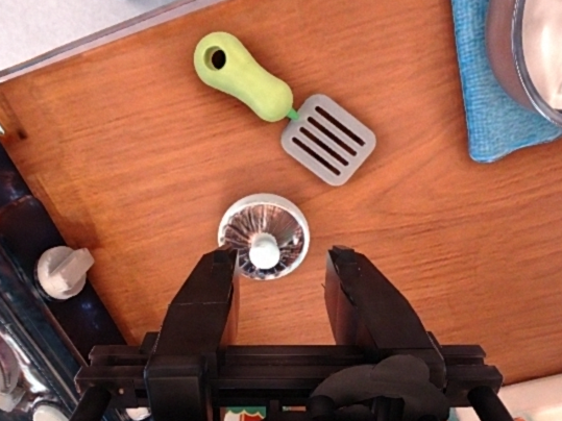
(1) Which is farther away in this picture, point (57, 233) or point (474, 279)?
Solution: Point (474, 279).
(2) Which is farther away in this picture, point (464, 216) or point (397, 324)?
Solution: Point (464, 216).
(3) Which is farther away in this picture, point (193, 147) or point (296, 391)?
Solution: Point (193, 147).
